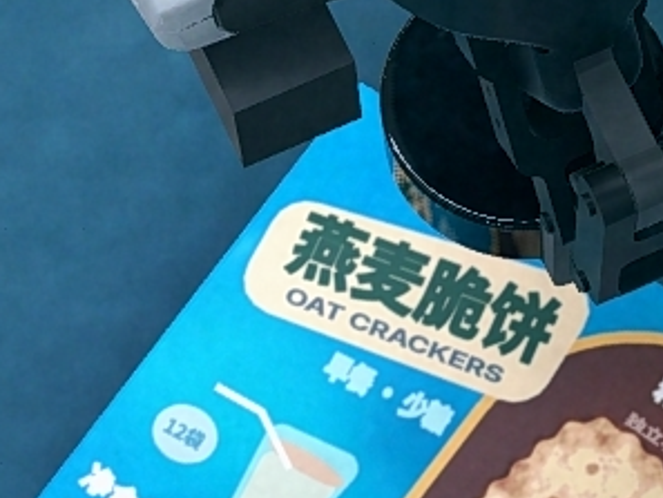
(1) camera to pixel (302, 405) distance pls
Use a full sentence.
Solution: Pixel (302, 405) sits 1.01 m from the camera.
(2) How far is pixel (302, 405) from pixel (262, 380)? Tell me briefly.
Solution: Straight-line distance, pixel (302, 405) to pixel (262, 380): 0.01 m.
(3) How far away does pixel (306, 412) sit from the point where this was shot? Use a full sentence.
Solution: From the viewpoint of this photo, pixel (306, 412) is 1.01 m away.
